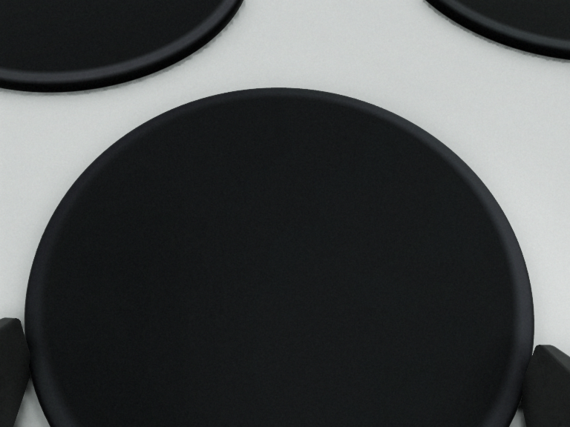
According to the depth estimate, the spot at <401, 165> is 0.141 meters from the camera.
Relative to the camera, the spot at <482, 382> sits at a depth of 0.112 meters.
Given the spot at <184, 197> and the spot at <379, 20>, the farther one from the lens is the spot at <379, 20>.
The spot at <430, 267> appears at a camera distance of 0.126 meters.
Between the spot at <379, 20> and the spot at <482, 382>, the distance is 0.117 meters.
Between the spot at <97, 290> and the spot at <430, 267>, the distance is 0.074 meters.
